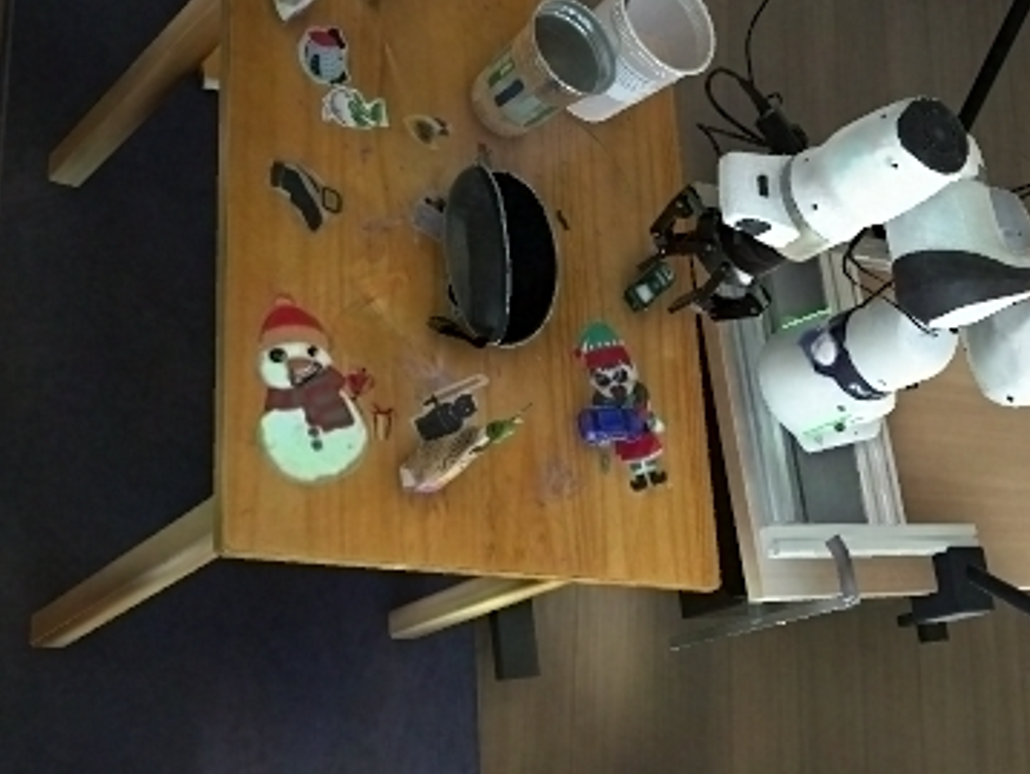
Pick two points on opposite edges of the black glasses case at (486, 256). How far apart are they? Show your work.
True size ≈ 10.5 cm
Opposite edges: (443, 250), (560, 268)
Size in the image = √((560 - 443)² + (268 - 250)²) = 118 px
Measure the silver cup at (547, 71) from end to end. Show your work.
True size ≈ 14.3 cm
Opposite edges: (490, 129), (599, 20)
Size in the image = √((599 - 490)² + (129 - 20)²) = 154 px
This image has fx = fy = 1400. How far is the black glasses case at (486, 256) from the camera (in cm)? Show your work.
Depth = focal length · true size / size in the image = 1400 · 10.5 / 118 = 124.6 cm
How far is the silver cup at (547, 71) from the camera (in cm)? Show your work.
Depth = focal length · true size / size in the image = 1400 · 14.3 / 154 = 130.0 cm
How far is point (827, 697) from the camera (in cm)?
274.9
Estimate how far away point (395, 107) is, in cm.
125.9
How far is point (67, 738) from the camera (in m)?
1.440
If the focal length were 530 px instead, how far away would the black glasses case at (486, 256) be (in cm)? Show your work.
Depth = focal length · true size / size in the image = 530 · 10.5 / 118 = 47.2 cm
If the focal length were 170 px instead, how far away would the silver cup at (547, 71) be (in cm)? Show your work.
Depth = focal length · true size / size in the image = 170 · 14.3 / 154 = 15.8 cm
